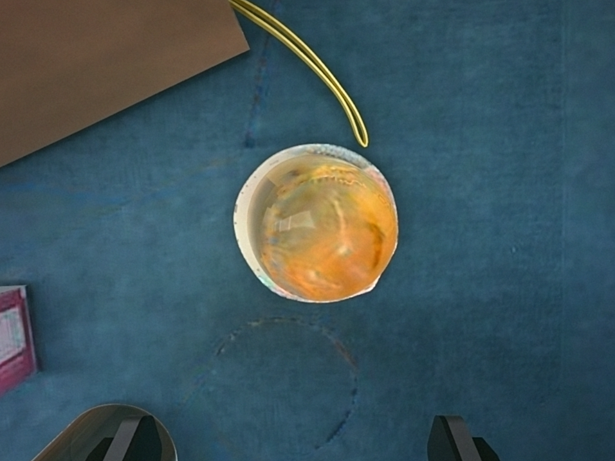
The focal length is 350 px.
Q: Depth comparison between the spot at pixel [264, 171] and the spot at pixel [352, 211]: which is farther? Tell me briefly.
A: The spot at pixel [264, 171], by depth.
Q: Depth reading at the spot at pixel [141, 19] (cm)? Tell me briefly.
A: Roughly 13.5 centimeters from the viewpoint.
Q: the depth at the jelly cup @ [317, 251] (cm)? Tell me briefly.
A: I'd estimate 15.0 centimeters.
